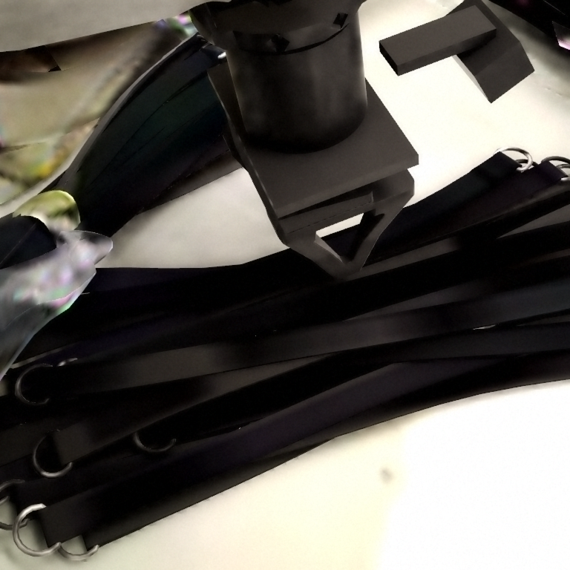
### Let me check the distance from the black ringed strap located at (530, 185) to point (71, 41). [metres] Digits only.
0.327

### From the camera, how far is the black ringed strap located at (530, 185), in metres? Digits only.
0.489

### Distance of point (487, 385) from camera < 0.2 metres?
no

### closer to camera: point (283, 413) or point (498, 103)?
point (283, 413)

